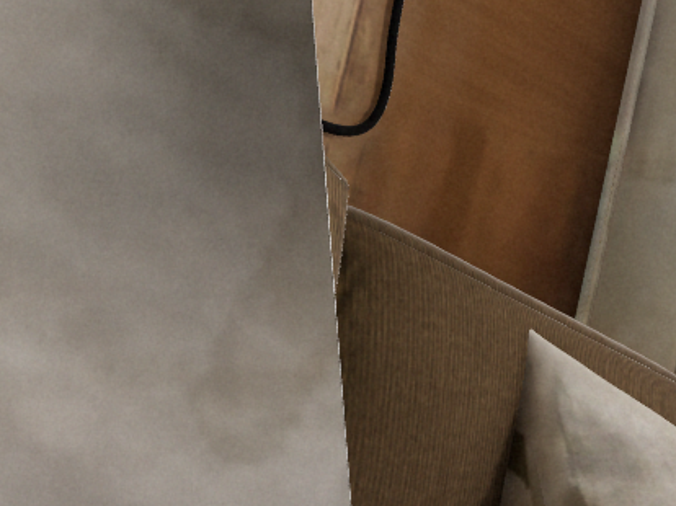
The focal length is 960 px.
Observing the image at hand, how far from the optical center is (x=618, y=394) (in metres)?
0.449

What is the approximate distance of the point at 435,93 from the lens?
1.127 metres

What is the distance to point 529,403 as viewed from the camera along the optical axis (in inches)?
17.13

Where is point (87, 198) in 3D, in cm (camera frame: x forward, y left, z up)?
(14.7, 3.6, 0.7)

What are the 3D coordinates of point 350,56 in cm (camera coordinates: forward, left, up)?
(101.8, -1.6, 19.9)

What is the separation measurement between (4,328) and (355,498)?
235mm

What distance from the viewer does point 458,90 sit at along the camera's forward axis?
45.63 inches

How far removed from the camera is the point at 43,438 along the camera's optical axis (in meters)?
0.157

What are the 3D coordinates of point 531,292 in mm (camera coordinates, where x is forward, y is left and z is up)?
(1329, -272, -56)

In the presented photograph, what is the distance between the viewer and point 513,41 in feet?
4.055

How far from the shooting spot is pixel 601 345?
20.19 inches

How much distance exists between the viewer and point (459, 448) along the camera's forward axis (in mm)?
404

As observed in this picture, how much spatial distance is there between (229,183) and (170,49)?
0.020 metres

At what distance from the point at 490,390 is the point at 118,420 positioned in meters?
0.288

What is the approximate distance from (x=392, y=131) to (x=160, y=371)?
0.942 metres

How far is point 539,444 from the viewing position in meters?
0.423
